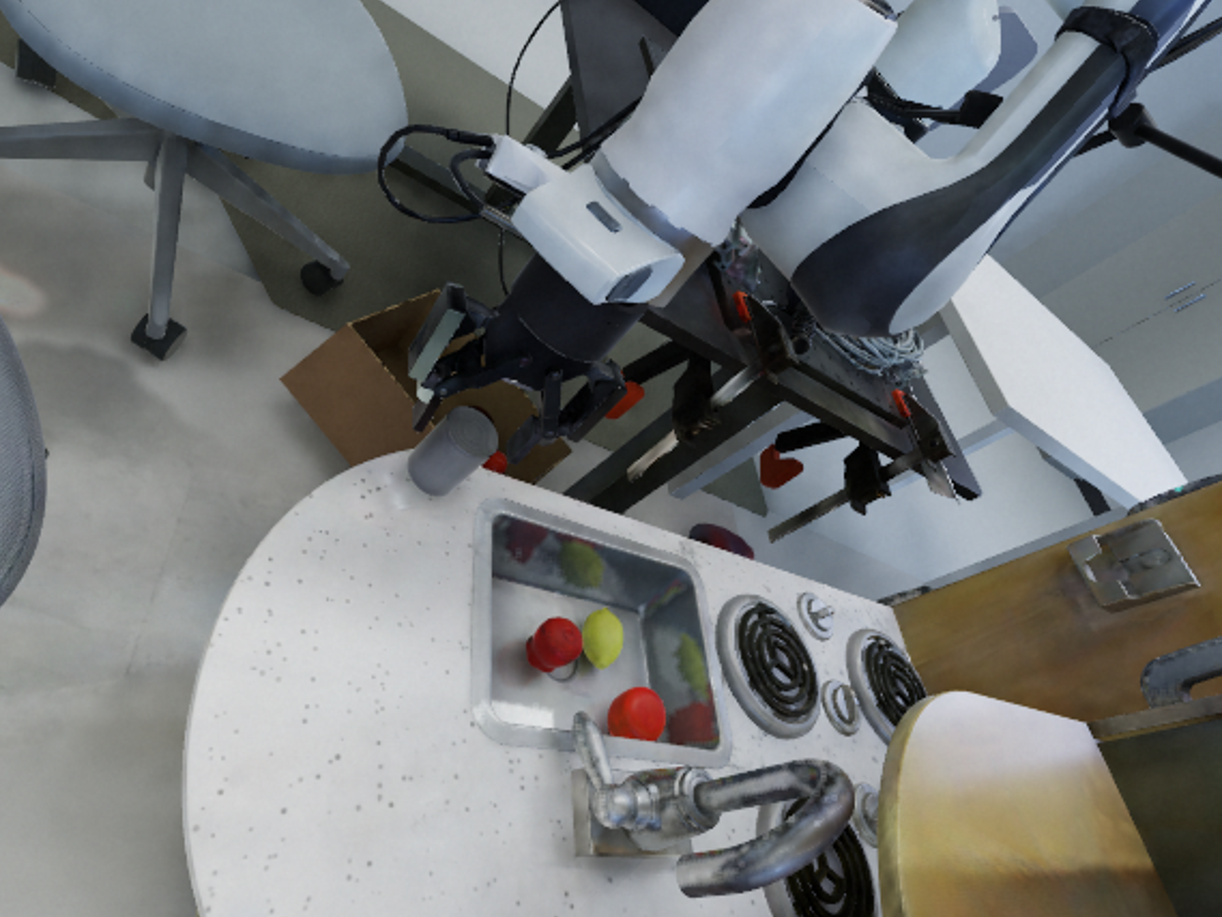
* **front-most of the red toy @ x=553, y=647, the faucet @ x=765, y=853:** The faucet
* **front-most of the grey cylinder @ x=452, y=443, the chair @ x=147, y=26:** The grey cylinder
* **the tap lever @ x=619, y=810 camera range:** 41.9 centimetres
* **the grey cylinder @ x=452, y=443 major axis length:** 7.3 centimetres
